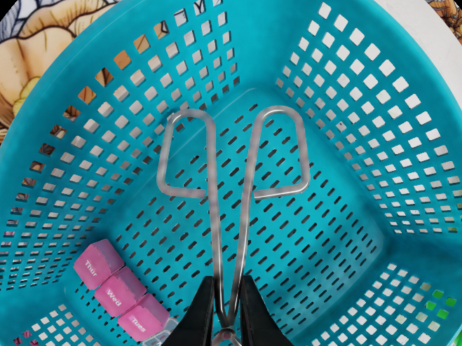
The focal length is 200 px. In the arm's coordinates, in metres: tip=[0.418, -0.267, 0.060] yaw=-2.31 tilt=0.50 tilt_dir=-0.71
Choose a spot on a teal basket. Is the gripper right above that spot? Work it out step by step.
Teal basket: pixel (266, 31)
Spot straight below the gripper: (229, 254)
Error right in the image ≈ 0.018 m
Error up in the image ≈ 0.145 m
Image right, in the arm's axes = (cos(yaw), sin(yaw)) = (cos(-2.31), sin(-2.31)) = (-0.674, -0.739)
Image up, in the arm's axes = (-sin(yaw), cos(yaw)) = (0.739, -0.674)
Move = error right × image right + error up × image up = 0.018 × (-0.674, -0.739) + 0.145 × (0.739, -0.674) = (0.095, -0.111) m
New position = tip + move = (0.418, -0.267) + (0.095, -0.111) = (0.513, -0.378) m
Distance to move = √(0.095² + (-0.111)²) = 0.146 m
Lined up (within 0.02 m)? 0.146 ≥ 0.02, so no
